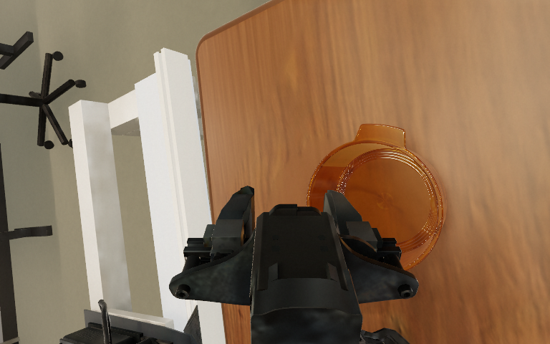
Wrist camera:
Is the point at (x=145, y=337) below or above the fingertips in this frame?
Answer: Below.
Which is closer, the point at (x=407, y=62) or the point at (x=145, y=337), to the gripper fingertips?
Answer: The point at (x=407, y=62).
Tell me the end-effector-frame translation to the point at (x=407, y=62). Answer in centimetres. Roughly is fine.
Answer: 8cm right, 7cm up, 7cm forward.
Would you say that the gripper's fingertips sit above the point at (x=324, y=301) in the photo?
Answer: Yes.
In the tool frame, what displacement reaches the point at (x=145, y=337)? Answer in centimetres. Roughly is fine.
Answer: 16cm left, 24cm down, 9cm forward.
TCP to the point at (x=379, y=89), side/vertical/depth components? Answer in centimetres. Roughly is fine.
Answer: 7cm right, 5cm up, 7cm forward.
